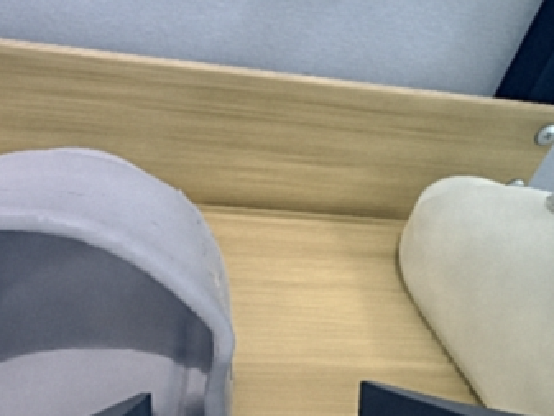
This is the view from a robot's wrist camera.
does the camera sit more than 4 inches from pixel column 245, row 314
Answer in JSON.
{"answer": true}
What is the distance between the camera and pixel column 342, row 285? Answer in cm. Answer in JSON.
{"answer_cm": 21.4}
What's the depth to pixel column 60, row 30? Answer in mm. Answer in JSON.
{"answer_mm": 215}
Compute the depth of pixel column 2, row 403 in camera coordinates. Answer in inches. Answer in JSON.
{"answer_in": 4.0}
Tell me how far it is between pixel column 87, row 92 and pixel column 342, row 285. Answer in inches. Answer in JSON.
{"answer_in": 6.3}
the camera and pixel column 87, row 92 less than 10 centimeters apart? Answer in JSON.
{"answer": false}
